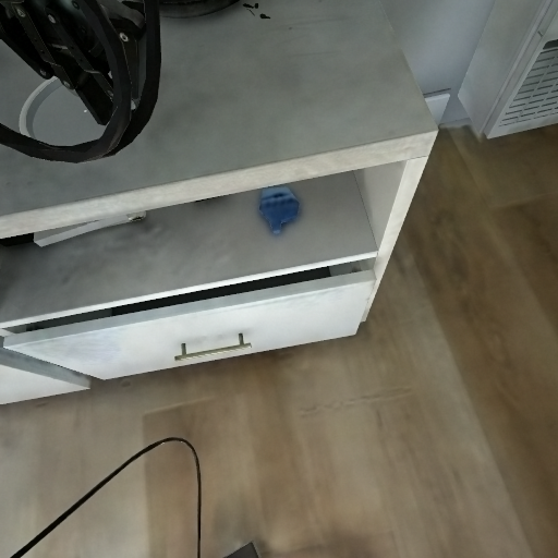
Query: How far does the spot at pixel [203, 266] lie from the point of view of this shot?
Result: 51.2 cm
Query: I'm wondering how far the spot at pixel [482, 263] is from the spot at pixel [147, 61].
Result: 91.4 cm
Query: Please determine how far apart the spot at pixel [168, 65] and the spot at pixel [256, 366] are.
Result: 63.6 cm
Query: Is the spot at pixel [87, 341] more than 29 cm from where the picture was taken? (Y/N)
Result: Y
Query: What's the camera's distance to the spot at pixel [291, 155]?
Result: 31.4 cm
